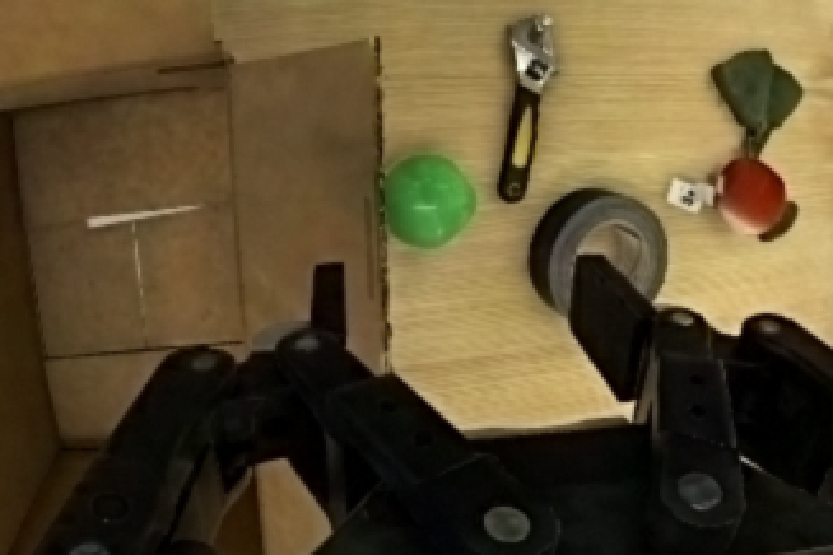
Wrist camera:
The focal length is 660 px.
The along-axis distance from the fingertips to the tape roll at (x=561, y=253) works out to 35.5 cm.
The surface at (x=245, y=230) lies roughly 14.3 cm from the fingertips.
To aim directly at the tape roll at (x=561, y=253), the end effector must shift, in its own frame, down.
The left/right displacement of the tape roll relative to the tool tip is 17.1 cm right.
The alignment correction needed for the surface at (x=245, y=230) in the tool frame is 6.9 cm left and 2.8 cm down.
